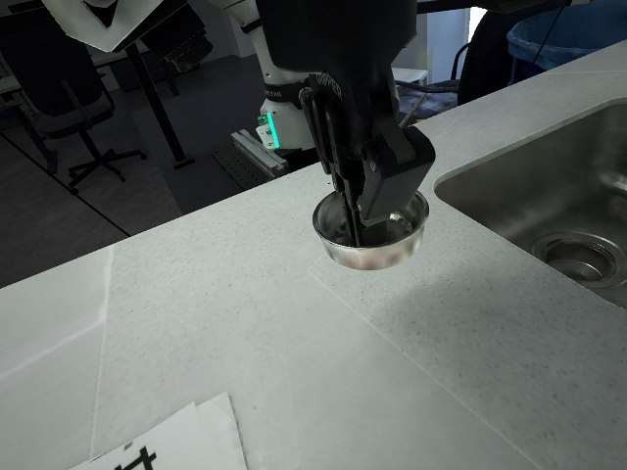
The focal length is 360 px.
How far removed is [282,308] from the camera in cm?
33.1

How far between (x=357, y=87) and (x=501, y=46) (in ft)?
4.07

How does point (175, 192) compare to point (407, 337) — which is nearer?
point (407, 337)

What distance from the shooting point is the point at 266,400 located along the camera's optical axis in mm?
265

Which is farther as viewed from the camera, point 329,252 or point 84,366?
point 84,366

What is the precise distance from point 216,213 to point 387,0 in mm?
378

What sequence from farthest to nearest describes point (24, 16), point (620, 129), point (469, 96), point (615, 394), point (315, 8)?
point (469, 96), point (24, 16), point (620, 129), point (615, 394), point (315, 8)

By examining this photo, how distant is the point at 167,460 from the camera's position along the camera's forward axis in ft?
0.80

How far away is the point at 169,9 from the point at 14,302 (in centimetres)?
45.8

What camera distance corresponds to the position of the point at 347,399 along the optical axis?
0.26 metres

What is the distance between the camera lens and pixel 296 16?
5.88 inches

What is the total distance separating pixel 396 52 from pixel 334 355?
0.21m

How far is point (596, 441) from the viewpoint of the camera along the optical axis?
20.9cm

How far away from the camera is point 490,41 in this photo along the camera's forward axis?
110.3 centimetres

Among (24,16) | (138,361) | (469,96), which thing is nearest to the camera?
(138,361)

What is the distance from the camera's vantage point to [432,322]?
290mm

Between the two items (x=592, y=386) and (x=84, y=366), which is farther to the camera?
(x=84, y=366)

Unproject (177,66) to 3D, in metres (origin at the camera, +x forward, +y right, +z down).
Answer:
(0.141, -0.053, -0.065)

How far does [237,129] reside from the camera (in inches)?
44.36

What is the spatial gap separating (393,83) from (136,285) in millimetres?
349

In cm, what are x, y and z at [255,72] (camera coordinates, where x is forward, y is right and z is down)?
(166.6, -26.7, -74.3)

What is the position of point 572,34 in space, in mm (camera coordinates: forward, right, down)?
(1127, 804, -622)

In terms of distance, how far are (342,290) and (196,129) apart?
1037 mm
